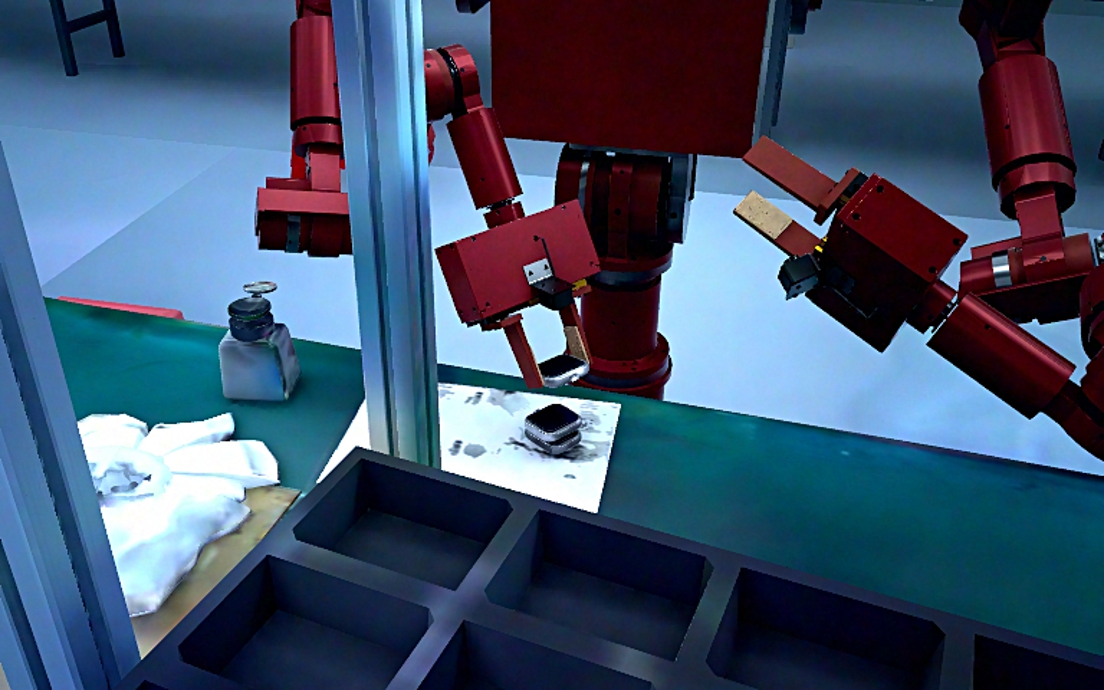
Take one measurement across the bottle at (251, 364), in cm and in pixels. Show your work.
Actual size ≈ 8.4 cm
Endpoints: (221, 368), (298, 360)
Apparent size = sqrt((298 - 221)^2 + (368 - 360)^2) = 77 px
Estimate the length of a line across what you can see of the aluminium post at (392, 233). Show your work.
Actual size ≈ 5.6 cm
Endpoints: (352, 237), (431, 231)
Apparent size = sqrt((431 - 352)^2 + (237 - 231)^2) = 79 px
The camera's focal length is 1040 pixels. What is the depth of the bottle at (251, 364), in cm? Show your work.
Depth = focal length * actual size / apparent size = 1040 * 8.4 / 77 = 113.5 cm
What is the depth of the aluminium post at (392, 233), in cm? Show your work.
Depth = focal length * actual size / apparent size = 1040 * 5.6 / 79 = 73.7 cm
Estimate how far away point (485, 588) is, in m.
0.406
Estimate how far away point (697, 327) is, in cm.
287.2
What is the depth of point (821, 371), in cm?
268.0
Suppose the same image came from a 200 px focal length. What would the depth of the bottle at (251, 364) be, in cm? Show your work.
Depth = focal length * actual size / apparent size = 200 * 8.4 / 77 = 21.8 cm
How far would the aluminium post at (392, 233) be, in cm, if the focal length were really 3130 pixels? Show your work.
Depth = focal length * actual size / apparent size = 3130 * 5.6 / 79 = 221.9 cm
